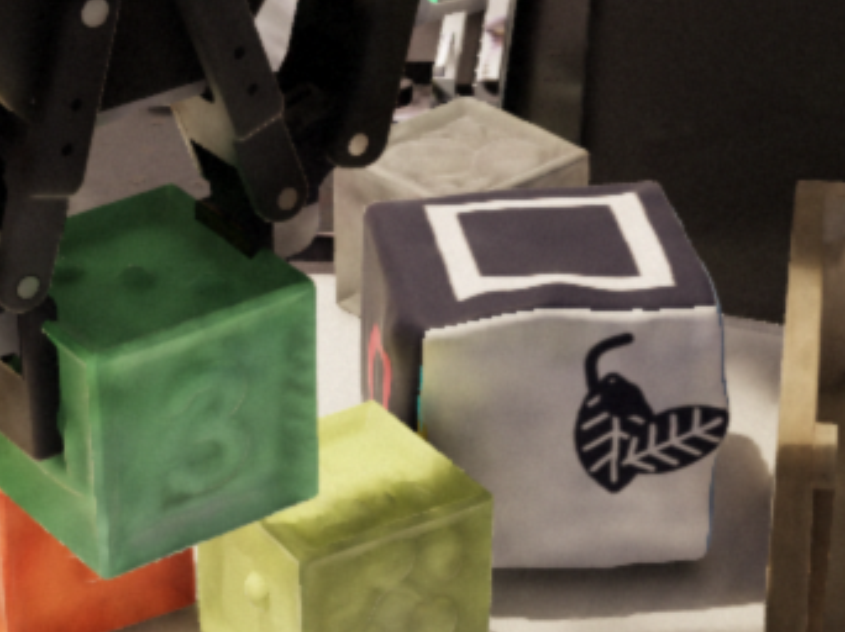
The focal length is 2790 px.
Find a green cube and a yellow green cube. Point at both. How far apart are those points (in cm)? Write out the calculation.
Green cube: at (193, 381), depth: about 55.3 cm
Yellow green cube: at (359, 559), depth: about 65.7 cm
Difference across the image: about 5.8 cm
Depth difference = 65.7 - 55.3 = 10.4 cm
Straight-line distance = sqrt(difference across the image^2 + depth difference^2) = sqrt(5.8^2 + 10.4^2) = 11.9 cm
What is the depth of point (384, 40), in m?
0.557
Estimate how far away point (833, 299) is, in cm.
77.3
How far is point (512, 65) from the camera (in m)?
1.134
